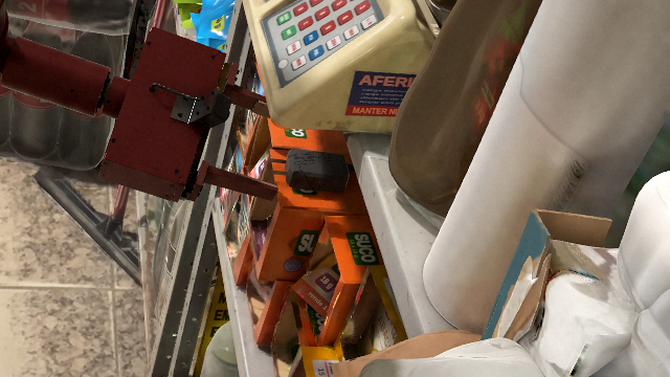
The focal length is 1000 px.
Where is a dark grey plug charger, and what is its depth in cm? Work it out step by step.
Location: (306, 174)
Edges: (308, 190), (313, 150)
Size in pixels = sqrt((313 - 308)^2 + (190 - 150)^2) = 40 px
Physical size: about 4.3 cm
Depth = focal length * physical size / size in pixels = 1000 * 4.3 / 40 = 107.5 cm
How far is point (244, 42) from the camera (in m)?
1.175
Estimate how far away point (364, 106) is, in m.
0.760
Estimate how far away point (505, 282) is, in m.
0.550
